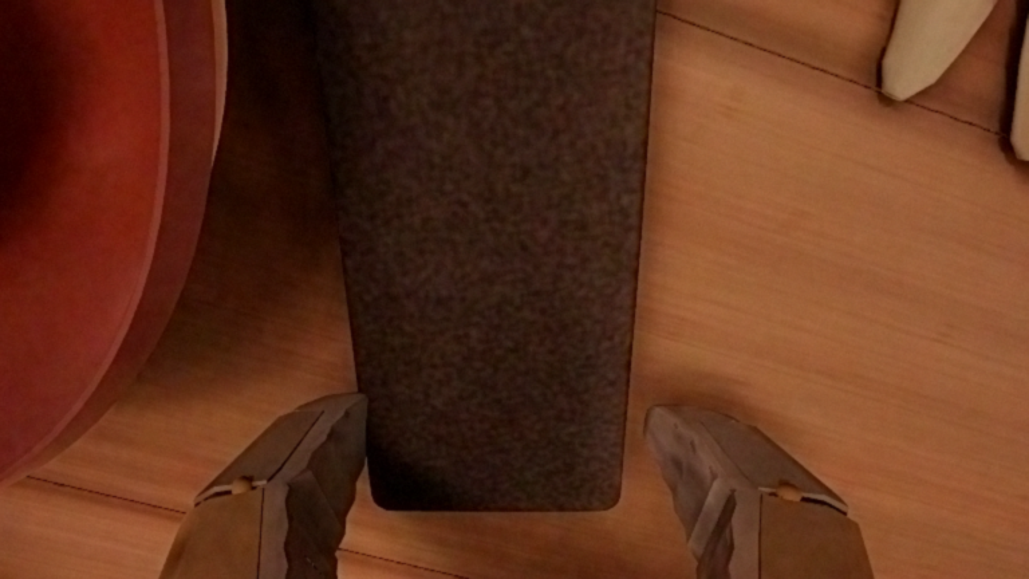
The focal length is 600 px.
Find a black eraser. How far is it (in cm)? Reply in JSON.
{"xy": [465, 255], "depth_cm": 10.1}
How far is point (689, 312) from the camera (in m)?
0.137
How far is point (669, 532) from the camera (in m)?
0.162
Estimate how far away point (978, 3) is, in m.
0.105
